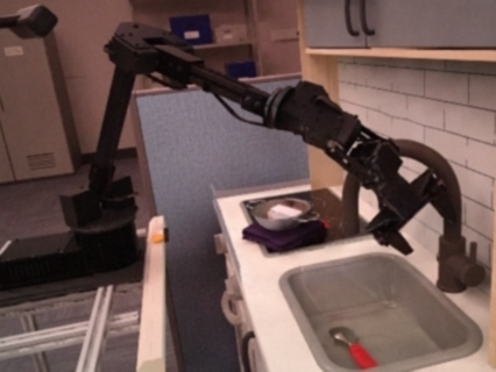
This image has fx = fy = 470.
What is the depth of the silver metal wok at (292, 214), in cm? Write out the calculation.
Real span ≈ 10.8 cm
Opposite edges: (251, 214), (318, 214)
Apparent span = 318 − 251 = 67 px
Depth = focal length × real span / apparent span = 470 × 10.8 / 67 = 75.8 cm
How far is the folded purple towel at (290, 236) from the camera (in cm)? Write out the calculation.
Real span ≈ 12.8 cm
Opposite edges: (242, 238), (320, 235)
Apparent span = √((320 − 242)² + (238 − 235)²) = 78 px
Depth = focal length × real span / apparent span = 470 × 12.8 / 78 = 77.1 cm
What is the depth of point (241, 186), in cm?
110.8
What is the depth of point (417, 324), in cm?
62.9
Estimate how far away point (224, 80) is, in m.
0.528
